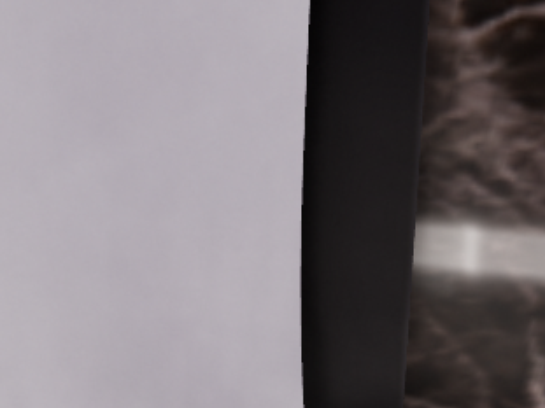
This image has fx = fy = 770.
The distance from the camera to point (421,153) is 8 centimeters.
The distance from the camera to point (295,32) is 7 centimeters.
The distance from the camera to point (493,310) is 9 centimeters.
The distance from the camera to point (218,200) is 8 centimeters.
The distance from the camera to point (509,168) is 8 centimeters.
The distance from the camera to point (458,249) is 9 centimeters.
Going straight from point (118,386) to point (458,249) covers 4 centimeters.
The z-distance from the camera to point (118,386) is 9 centimeters.
